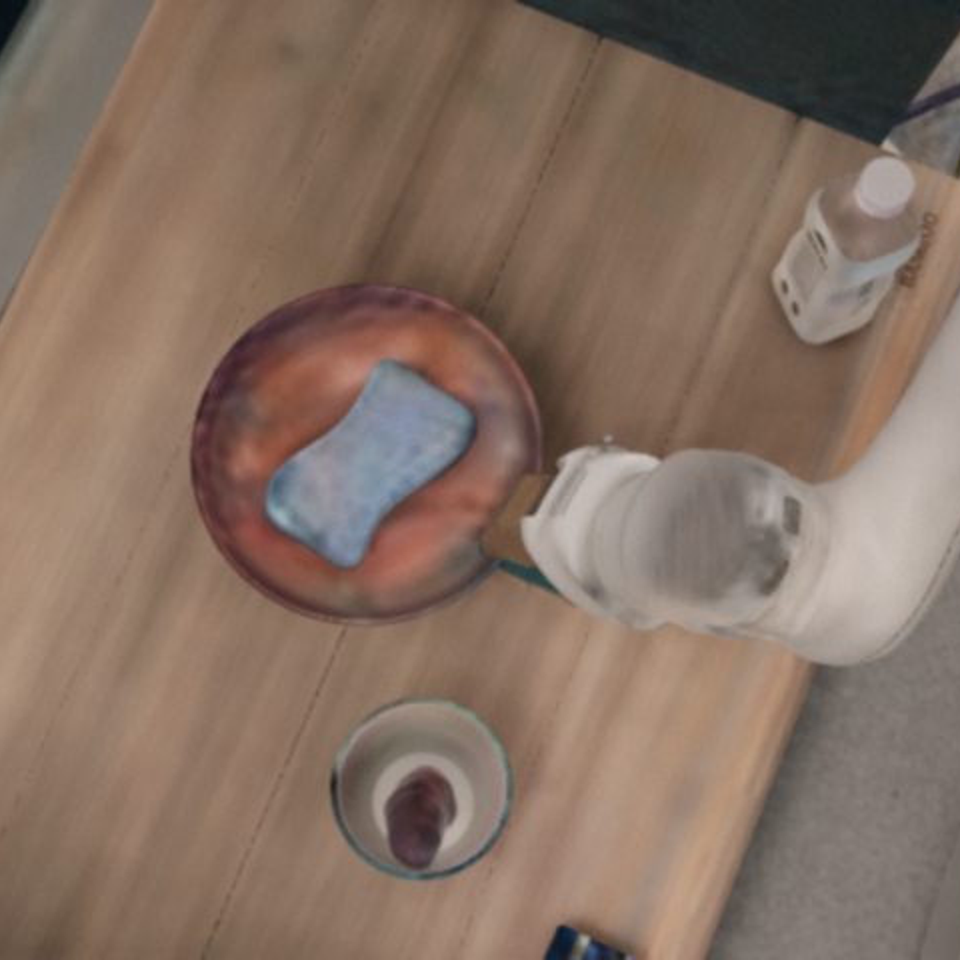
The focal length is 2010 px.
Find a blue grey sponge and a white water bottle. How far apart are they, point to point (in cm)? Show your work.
Blue grey sponge: pixel (381, 431), depth ≈ 120.0 cm
White water bottle: pixel (853, 265), depth ≈ 120.1 cm
Offset across the image ≈ 29.9 cm
Depth offset = 120.1 - 120.0 = 0.1 cm
Total distance = √(offset across the image² + depth offset²) = √(29.9² + 0.1²) = 29.9 cm
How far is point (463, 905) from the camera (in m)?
1.263
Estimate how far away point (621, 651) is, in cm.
130.2
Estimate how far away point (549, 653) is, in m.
1.301
